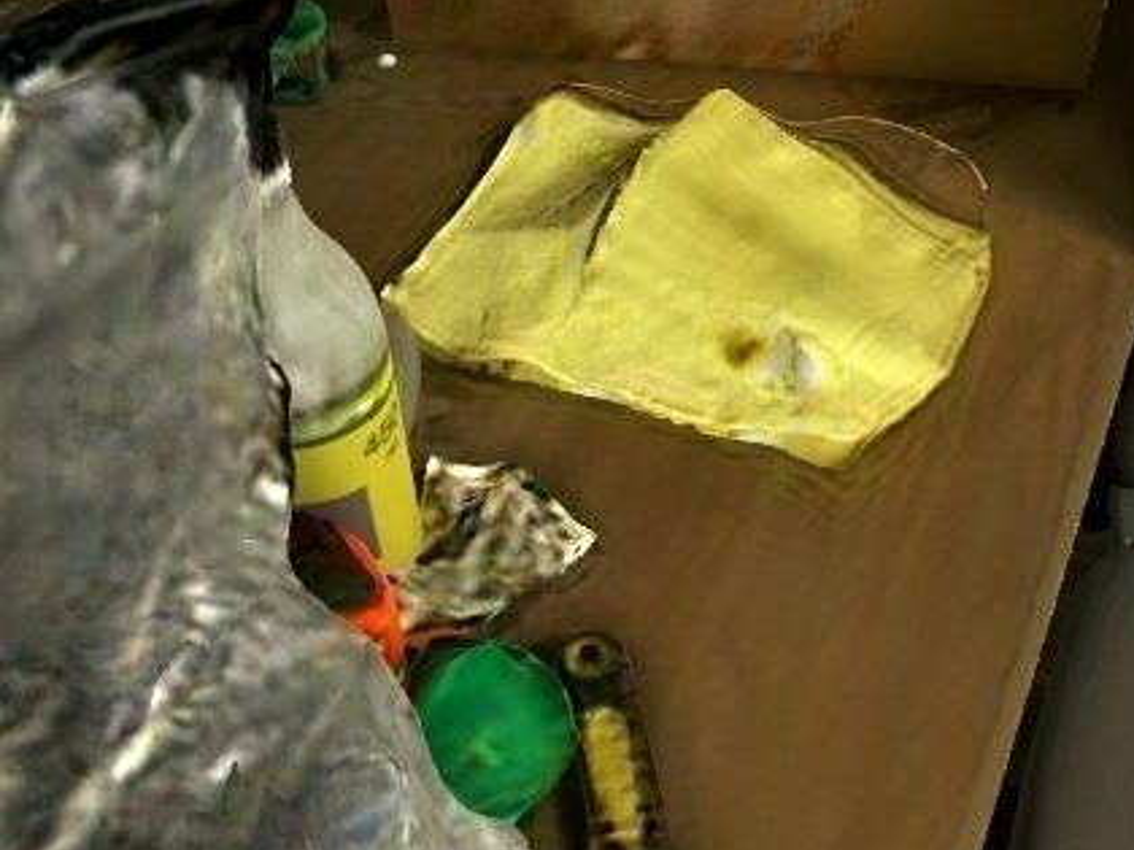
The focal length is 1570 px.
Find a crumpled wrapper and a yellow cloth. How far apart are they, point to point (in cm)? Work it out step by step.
Crumpled wrapper: pixel (503, 522), depth ≈ 55.8 cm
Yellow cloth: pixel (670, 317), depth ≈ 62.4 cm
Difference in the image plane ≈ 9.9 cm
Depth difference = 62.4 − 55.8 = 6.6 cm
Straight-line distance = √(difference in the image plane² + depth difference²) = √(9.9² + 6.6²) = 11.9 cm
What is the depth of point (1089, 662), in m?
0.706
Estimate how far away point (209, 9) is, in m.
0.394
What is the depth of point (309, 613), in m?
0.424
